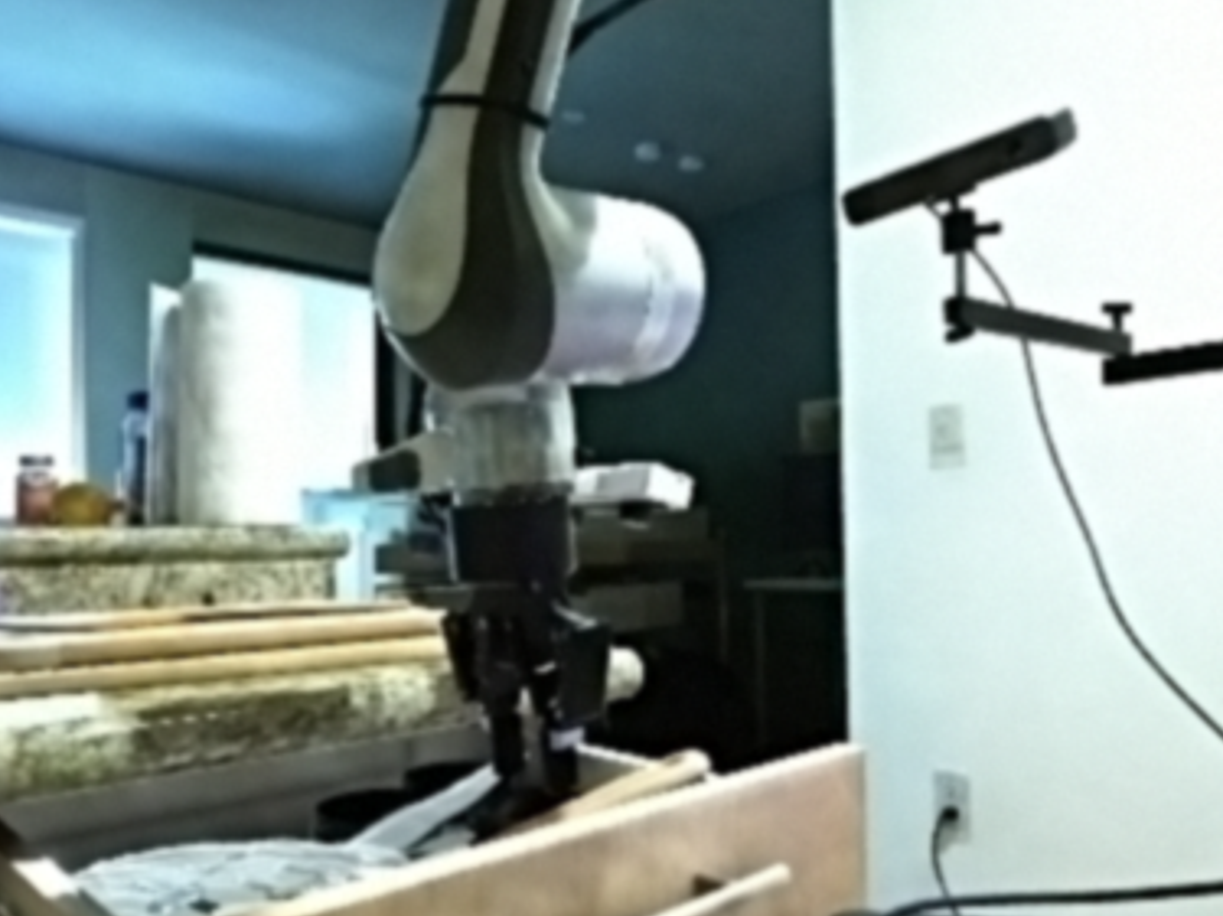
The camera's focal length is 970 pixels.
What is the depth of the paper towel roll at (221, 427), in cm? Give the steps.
Actual size ≈ 27.7 cm
Edges: (221, 277), (221, 527)
Size in the image = 527 − 277 = 250 px
Distance from the camera = focal length × actual size / size in the image = 970 × 27.7 / 250 = 107.5 cm
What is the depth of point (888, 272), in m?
1.89
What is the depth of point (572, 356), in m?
0.46
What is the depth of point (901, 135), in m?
1.87
